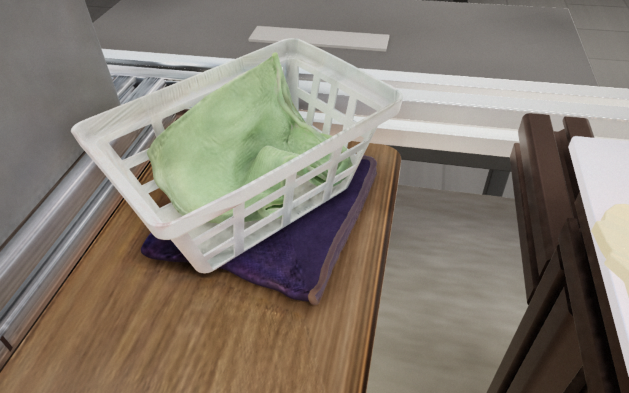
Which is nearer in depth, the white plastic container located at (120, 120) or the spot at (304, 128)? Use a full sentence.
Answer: Comparing the white plastic container located at (120, 120) with the spot at (304, 128), the nearer to the camera is the white plastic container located at (120, 120).
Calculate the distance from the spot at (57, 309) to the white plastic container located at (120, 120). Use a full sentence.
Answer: A string stretched from the spot at (57, 309) to the white plastic container located at (120, 120) would measure 105 millimeters.
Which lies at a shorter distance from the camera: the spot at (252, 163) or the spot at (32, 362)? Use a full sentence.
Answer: Of the spot at (32, 362) and the spot at (252, 163), the one nearer the lens is the spot at (32, 362).
